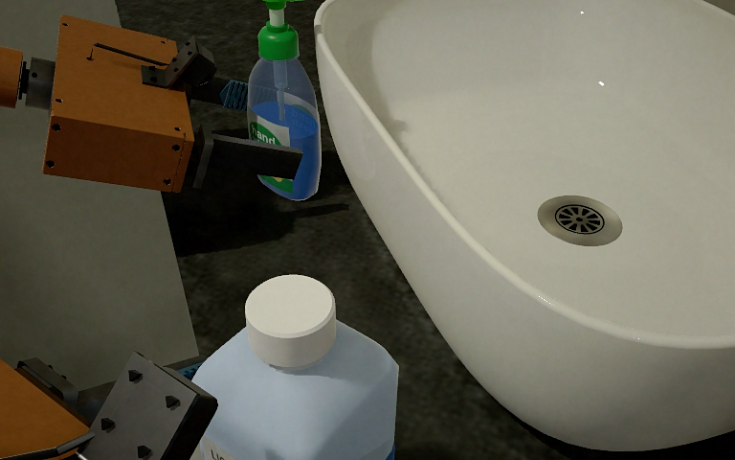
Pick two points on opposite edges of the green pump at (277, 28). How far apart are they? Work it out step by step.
Physical size ≈ 2.5 cm
Opposite edges: (262, 28), (295, 30)
Apparent size = √((295 - 262)² + (30 - 28)²) = 33 px
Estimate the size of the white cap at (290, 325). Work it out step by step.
Physical size ≈ 3.6 cm
Opposite edges: (290, 275), (290, 367)
Apparent size = 367 - 275 = 92 px
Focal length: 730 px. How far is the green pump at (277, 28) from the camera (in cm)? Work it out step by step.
Depth = focal length × physical size / apparent size = 730 × 2.5 / 33 = 55.3 cm
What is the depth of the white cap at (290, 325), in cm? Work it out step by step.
Depth = focal length × physical size / apparent size = 730 × 3.6 / 92 = 28.6 cm
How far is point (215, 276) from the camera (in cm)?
52.5
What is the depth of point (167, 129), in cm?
47.6
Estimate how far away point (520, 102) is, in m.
0.683
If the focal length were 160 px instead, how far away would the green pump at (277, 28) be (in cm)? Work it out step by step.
Depth = focal length × physical size / apparent size = 160 × 2.5 / 33 = 12.1 cm
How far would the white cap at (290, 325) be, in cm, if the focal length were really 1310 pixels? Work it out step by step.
Depth = focal length × physical size / apparent size = 1310 × 3.6 / 92 = 51.3 cm
